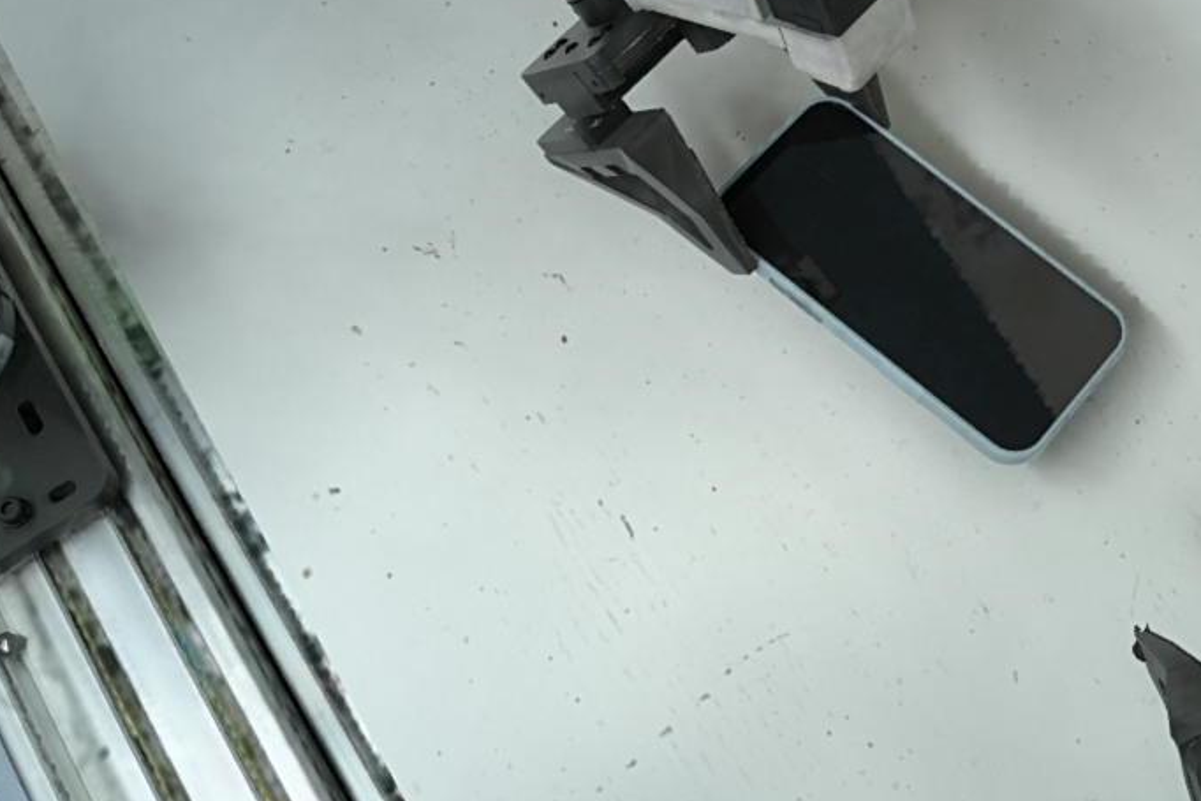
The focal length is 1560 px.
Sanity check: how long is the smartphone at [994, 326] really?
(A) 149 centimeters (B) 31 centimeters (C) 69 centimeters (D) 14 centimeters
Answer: D
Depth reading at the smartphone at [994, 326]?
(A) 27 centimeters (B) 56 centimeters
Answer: B
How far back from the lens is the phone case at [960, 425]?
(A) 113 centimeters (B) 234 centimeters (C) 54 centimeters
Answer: C
